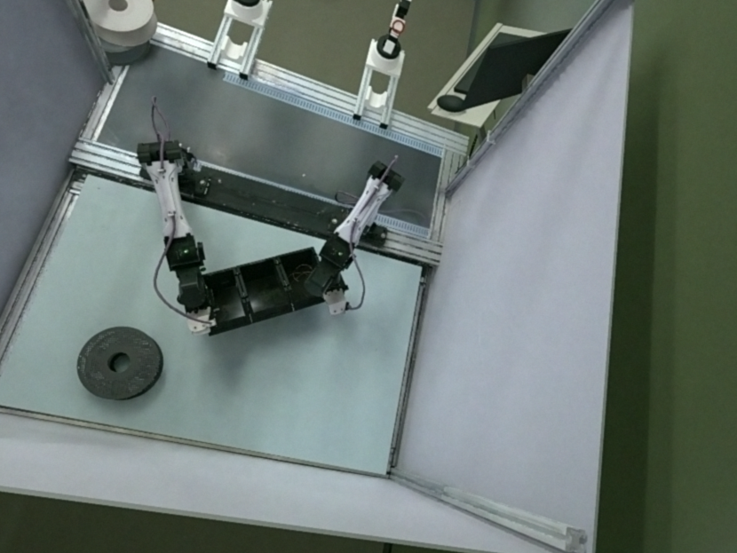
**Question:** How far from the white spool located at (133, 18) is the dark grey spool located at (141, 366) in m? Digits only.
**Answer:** 1.1

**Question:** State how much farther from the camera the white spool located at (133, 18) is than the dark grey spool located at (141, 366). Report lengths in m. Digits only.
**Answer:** 0.2

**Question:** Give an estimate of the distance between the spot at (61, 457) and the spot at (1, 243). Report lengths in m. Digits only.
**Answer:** 0.9

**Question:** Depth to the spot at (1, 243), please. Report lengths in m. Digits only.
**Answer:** 1.3

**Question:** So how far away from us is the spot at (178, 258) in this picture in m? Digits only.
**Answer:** 1.2

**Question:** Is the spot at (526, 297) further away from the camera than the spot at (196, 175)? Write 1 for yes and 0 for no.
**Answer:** 0

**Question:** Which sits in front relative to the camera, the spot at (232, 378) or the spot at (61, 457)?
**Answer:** spot at (61, 457)

